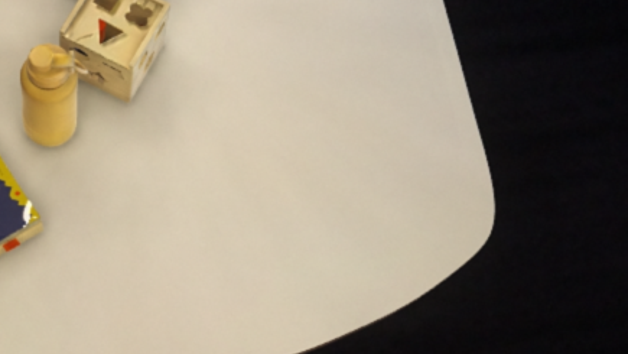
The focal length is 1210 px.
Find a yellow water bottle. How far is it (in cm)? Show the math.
Location: (59, 107)
Endpoints: (21, 102), (76, 102)
Span in pixels = 76 - 21 = 55 px
Actual span ≈ 8.8 cm
Depth = focal length × actual span / span in pixels = 1210 × 8.8 / 55 = 193.6 cm
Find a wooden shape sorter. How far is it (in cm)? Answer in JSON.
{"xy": [121, 49], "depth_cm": 201.9}
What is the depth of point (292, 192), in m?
2.080
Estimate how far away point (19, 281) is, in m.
1.984
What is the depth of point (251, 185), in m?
2.080
